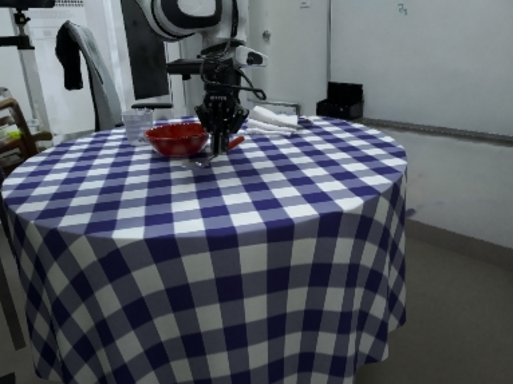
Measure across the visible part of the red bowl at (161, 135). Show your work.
Actual size ~ 13.4 cm
Edges: (148, 140), (207, 140)
Apparent size = 207 - 148 = 59 px
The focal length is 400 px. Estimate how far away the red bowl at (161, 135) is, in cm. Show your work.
Depth = focal length * actual size / apparent size = 400 * 13.4 / 59 = 90.8 cm
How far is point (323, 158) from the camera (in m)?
0.870
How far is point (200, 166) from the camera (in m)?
0.786
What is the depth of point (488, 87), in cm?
155.7
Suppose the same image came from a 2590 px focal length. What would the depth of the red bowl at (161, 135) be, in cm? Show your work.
Depth = focal length * actual size / apparent size = 2590 * 13.4 / 59 = 588.2 cm
